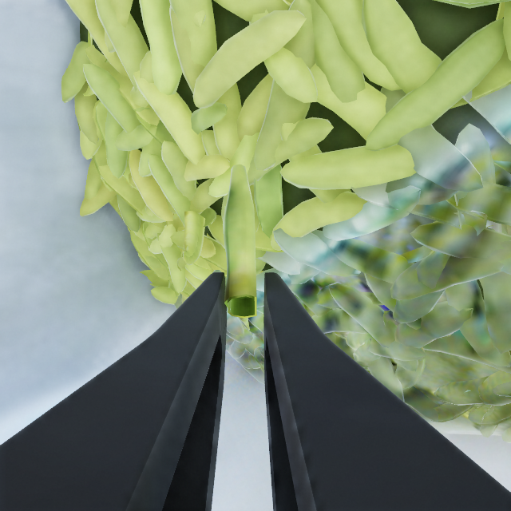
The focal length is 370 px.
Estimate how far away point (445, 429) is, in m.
0.194
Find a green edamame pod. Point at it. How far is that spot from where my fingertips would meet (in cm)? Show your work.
Where the fingertips would meet: pixel (245, 293), depth ≈ 9.1 cm
Green edamame pod: pixel (235, 247), depth ≈ 7.7 cm
Ahead = object depth − fingertip depth = 7.7 − 9.1 = -1.4 cm
Right of the fingertips ≈ -0.2 cm
Down from the fingertips ≈ -1.1 cm
Straight-line distance = √(ahead² + right² + down²) = √((-1.4)² + (-0.2)² + (-1.1)²) = 1.8 cm
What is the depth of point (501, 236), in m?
0.109
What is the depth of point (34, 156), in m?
0.187
